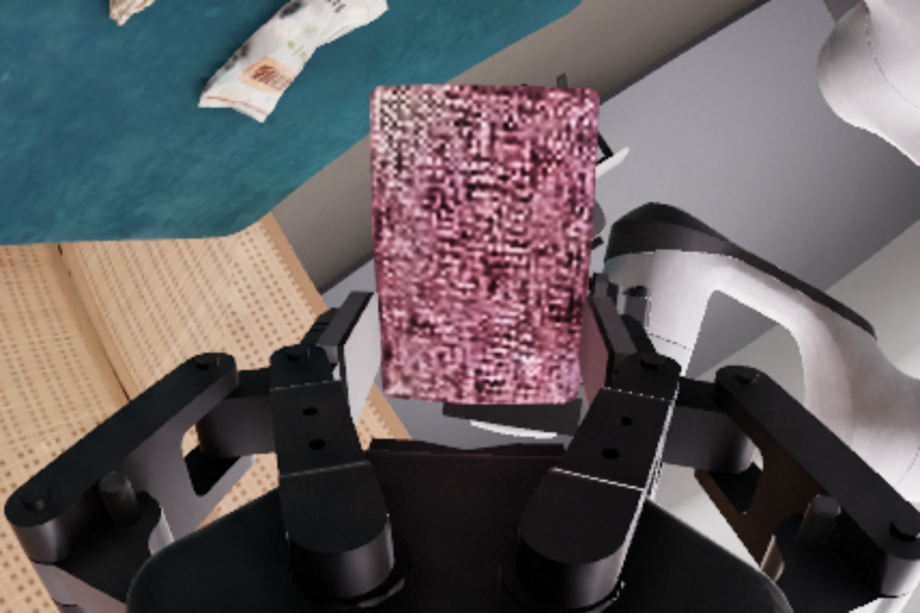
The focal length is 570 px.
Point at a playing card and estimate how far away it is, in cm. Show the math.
Pixel: (521, 218)
Edge pixels: (374, 244), (591, 244)
Apparent size = 591 - 374 = 217 px
True size ≈ 5.7 cm
Distance from the camera = focal length * true size / apparent size = 570 * 5.7 / 217 = 15.0 cm
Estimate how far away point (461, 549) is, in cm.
6.5
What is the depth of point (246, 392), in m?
0.11
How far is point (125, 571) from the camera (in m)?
0.06
